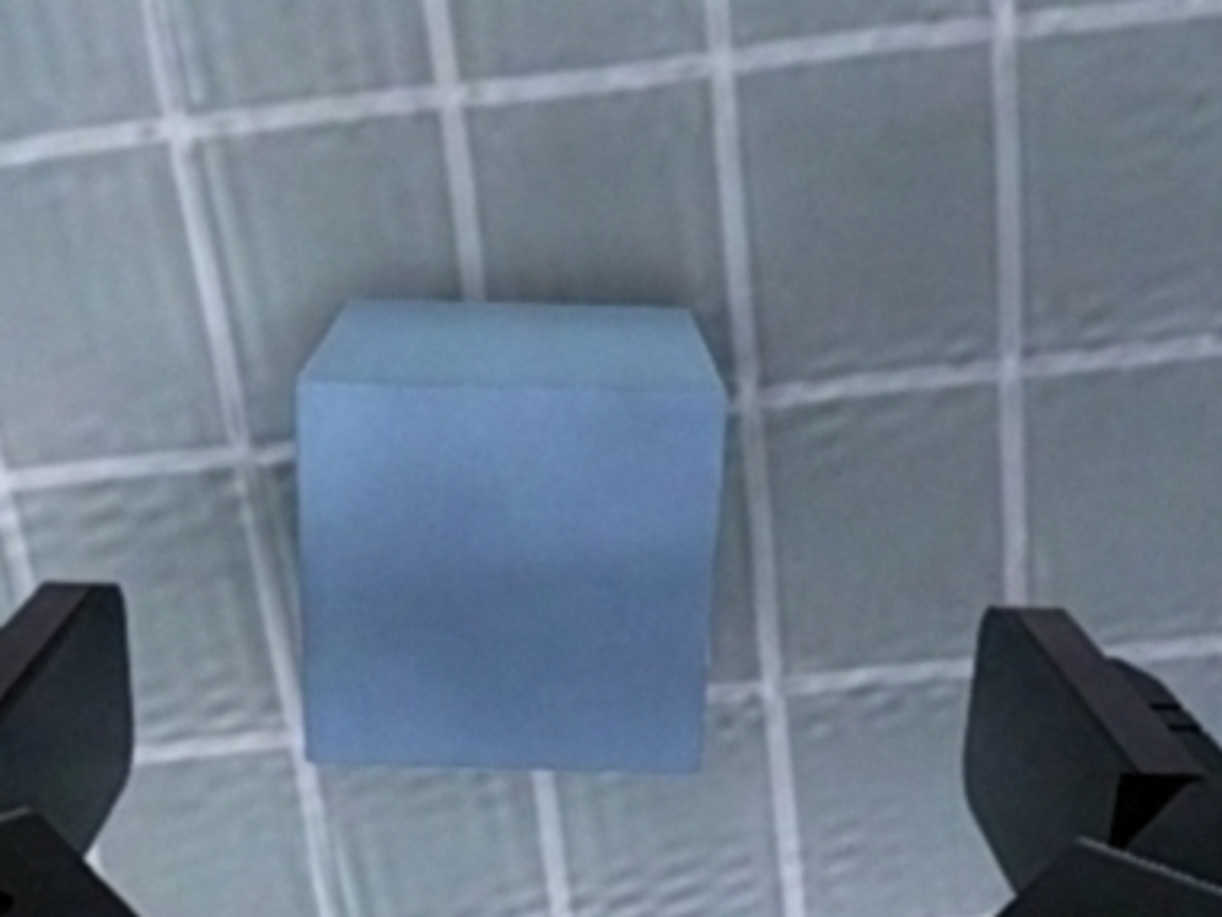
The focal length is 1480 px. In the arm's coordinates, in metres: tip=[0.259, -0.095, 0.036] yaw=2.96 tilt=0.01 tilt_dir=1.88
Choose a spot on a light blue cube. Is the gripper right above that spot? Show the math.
Light blue cube: at (574, 533)
Spot straight below the gripper: (548, 568)
Gap right in the picture ≈ 0.003 m
Gap up in the picture ≈ 0.005 m
Picture right, in the arm's axes = (cos(yaw), sin(yaw)) = (cos(2.96), sin(2.96)) = (-0.984, 0.181)
Picture up, in the arm's axes = (-sin(yaw), cos(yaw)) = (-0.181, -0.984)
Move = gap right × picture right + gap up × picture up = 0.003 × (-0.984, 0.181) + 0.005 × (-0.181, -0.984) = (-0.004, -0.004) m
Target = tip + move = (0.259, -0.095) + (-0.004, -0.004) = (0.255, -0.099) m
Distance to move = √((-0.004)² + (-0.004)²) = 0.006 m
Lined up (within 0.02 m)? 0.006 < 0.02, so yes
